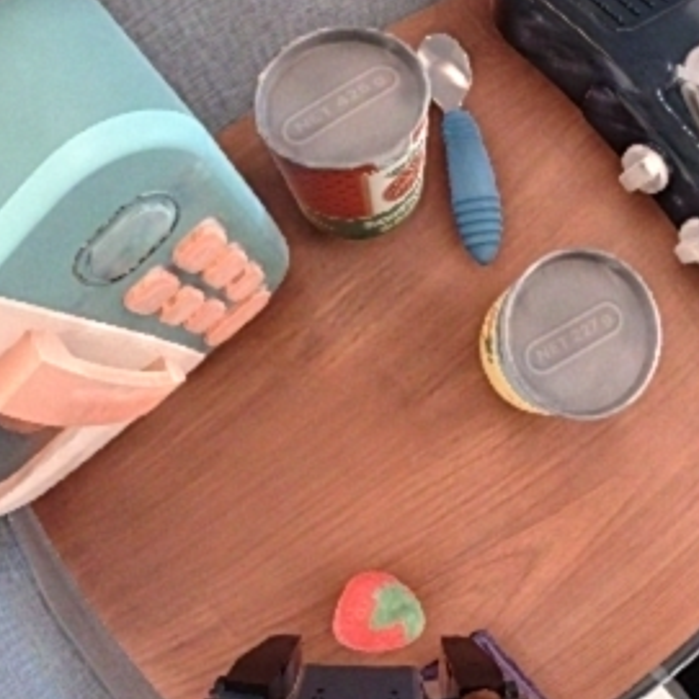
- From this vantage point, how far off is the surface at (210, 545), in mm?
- Maybe 230 mm.
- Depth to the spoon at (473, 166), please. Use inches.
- The spoon at (473, 166) sits about 8.4 in away.
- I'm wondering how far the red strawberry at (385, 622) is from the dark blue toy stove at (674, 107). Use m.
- roughly 0.278 m
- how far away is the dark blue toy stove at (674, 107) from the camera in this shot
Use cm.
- Close to 18.2 cm.
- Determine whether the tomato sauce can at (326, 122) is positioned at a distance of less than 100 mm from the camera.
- No
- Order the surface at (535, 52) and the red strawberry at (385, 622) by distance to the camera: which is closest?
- It looks like the red strawberry at (385, 622) is nearer.
